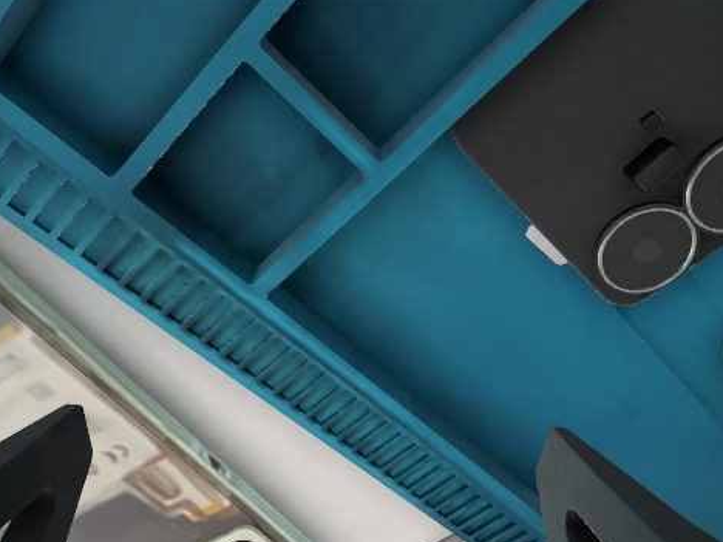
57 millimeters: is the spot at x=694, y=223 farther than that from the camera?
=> yes
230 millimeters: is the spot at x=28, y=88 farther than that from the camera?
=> no
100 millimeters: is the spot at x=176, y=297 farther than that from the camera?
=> yes
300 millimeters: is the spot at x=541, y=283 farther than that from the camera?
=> no
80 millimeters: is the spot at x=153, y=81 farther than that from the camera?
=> yes
